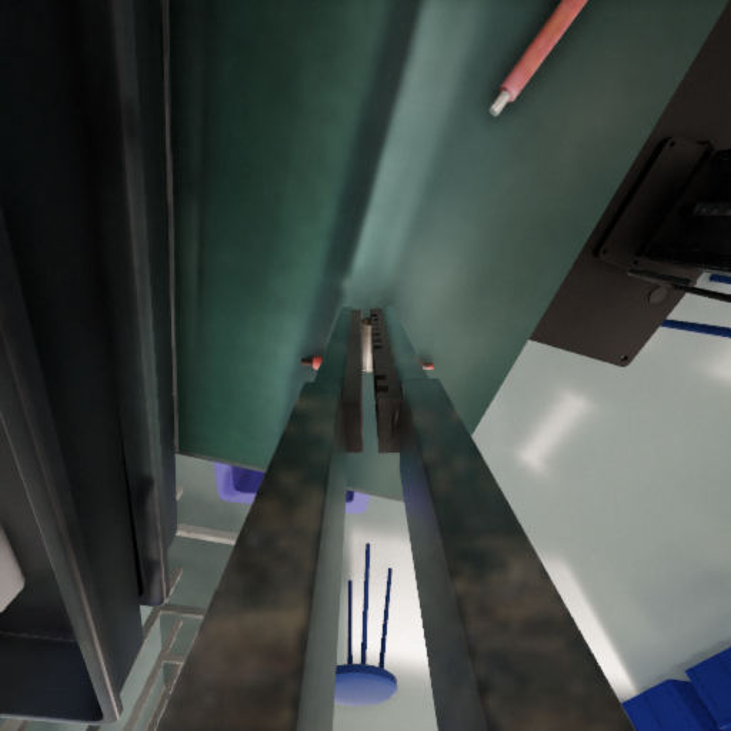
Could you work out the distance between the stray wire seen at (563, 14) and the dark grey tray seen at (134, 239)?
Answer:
4.7 inches
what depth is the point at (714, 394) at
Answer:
39.7 inches
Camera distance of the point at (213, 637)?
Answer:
0.7 inches
